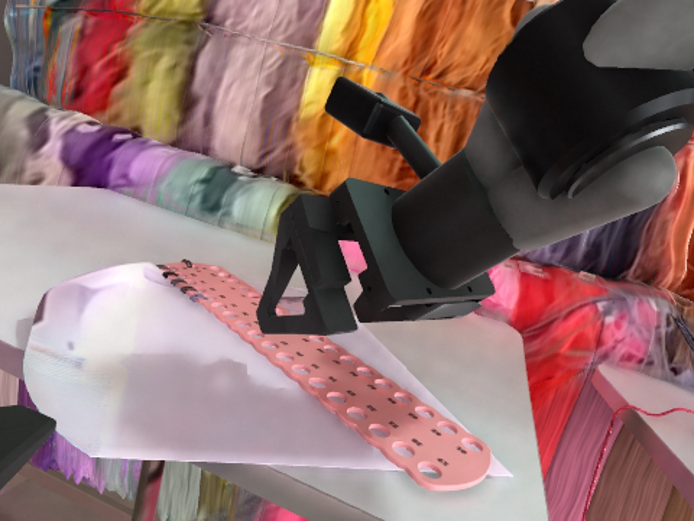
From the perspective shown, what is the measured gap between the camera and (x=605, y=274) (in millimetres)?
539

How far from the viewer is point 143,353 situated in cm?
24.7

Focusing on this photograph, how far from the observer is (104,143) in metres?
0.67

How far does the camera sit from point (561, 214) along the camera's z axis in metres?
0.17

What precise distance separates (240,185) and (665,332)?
1.780 feet

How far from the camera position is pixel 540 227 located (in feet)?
0.58

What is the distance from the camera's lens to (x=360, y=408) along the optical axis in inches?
9.43

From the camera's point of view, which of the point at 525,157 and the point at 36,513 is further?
the point at 36,513

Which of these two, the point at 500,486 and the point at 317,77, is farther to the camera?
the point at 317,77

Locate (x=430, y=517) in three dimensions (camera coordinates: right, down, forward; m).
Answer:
(0.034, 0.104, 0.182)

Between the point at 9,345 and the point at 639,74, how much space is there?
0.935 ft

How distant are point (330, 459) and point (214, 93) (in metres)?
0.60

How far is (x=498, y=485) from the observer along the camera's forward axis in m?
0.21

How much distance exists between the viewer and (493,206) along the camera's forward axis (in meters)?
0.19

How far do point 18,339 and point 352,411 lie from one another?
0.566 ft

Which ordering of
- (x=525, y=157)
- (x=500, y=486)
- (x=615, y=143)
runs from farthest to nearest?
(x=500, y=486) → (x=525, y=157) → (x=615, y=143)

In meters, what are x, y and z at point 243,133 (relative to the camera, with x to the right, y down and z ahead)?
(-0.149, -0.183, 0.660)
